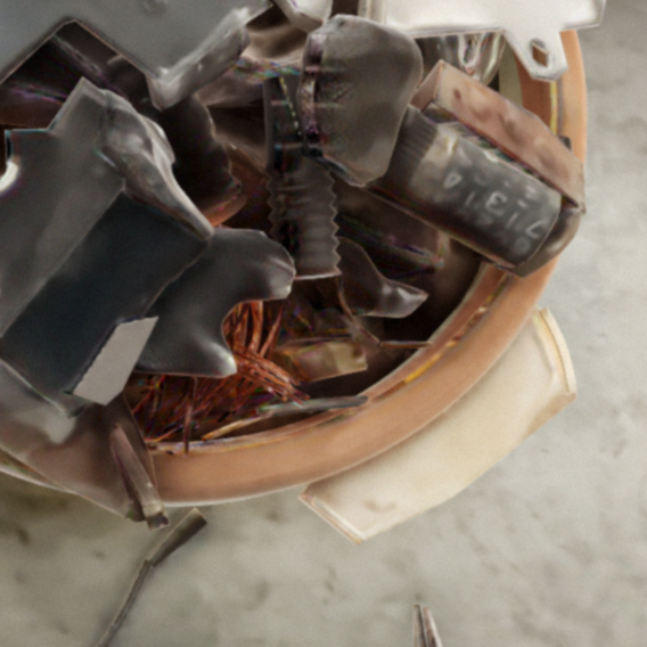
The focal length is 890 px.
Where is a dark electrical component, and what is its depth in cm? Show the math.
Position in the image: (478, 142)
Edges: (450, 236), (527, 110)
Size in the image = √((527 − 450)² + (236 − 110)²) = 148 px
Real size ≈ 3.2 cm
Distance from the camera = focal length × real size / size in the image = 890 × 3.2 / 148 = 19.2 cm
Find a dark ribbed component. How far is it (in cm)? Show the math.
Position in the image: (314, 124)
Edges: (264, 106), (391, 154)
Size in the image = √((391 − 264)² + (154 − 106)²) = 136 px
Real size ≈ 2.9 cm
Distance from the camera = focal length × real size / size in the image = 890 × 2.9 / 136 = 19.0 cm
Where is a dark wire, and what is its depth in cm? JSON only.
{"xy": [185, 529], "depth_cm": 26.3}
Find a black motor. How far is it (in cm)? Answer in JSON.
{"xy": [9, 289], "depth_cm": 15.7}
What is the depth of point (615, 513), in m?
0.273
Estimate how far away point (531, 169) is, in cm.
18.7
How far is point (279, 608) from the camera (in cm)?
26.3
